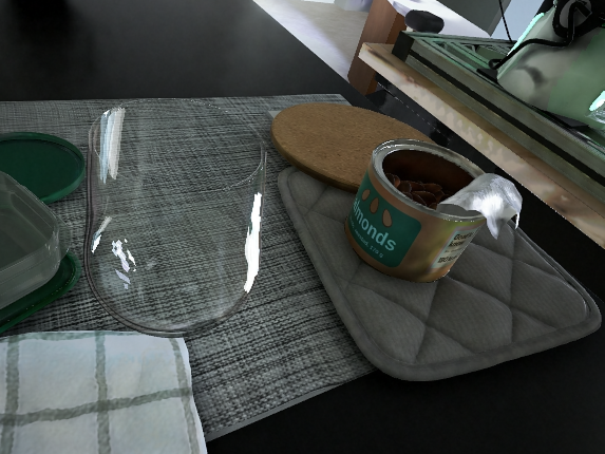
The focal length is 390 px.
Question: Which is further into the scene, the clear glass or the opened can at (x=413, y=245)?
Answer: The opened can

Question: how wide the clear glass is?
Answer: 72 mm

Question: what length is the clear glass
Answer: 112 mm

Question: Say the depth of the grey quilted pot holder.
Answer: 249 mm

